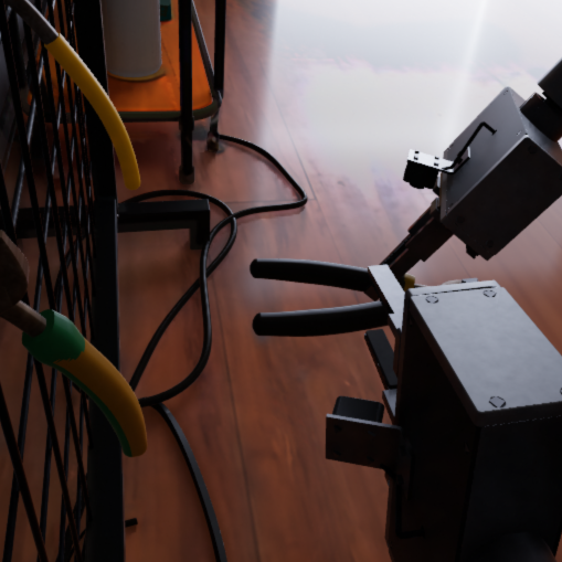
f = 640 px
Question: How far off is the black wire grid rack located at (x=104, y=314) from the black handled pliers located at (x=297, y=328) (centimetres)?
Answer: 33.7 cm.

Question: What is the distance between the camera and pixel (x=425, y=177) (centimetres)?
Answer: 47.4 cm.

Question: From where this photo was taken, how far away is pixel (x=479, y=195) (centimetres)?
Answer: 40.2 cm.

Question: Who's closer to the camera, the black handled pliers located at (x=297, y=328) or the orange shelved trolley located at (x=167, y=85)?
Answer: The black handled pliers.

Question: Please report the distance between the lens and the black wire grid rack located at (x=104, y=314). Use centimetres.
Answer: 73.4 cm.

